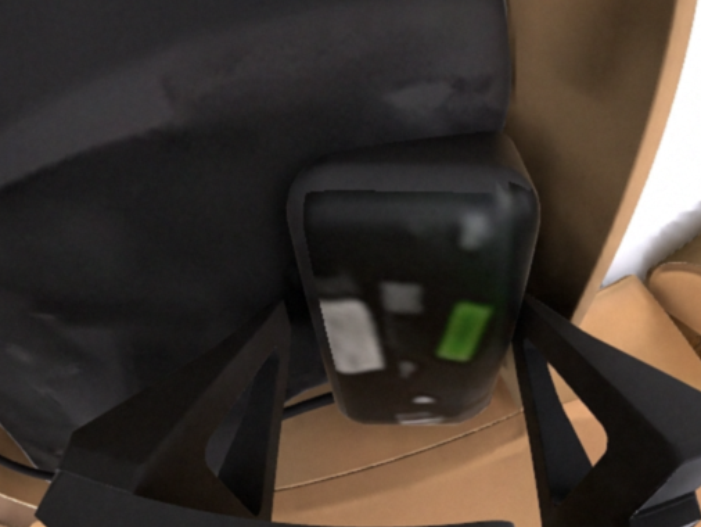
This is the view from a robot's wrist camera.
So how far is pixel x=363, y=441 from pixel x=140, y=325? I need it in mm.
101 mm

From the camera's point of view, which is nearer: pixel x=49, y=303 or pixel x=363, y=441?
pixel x=49, y=303

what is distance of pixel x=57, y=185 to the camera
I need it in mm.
72 mm

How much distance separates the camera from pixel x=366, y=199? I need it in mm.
79 mm

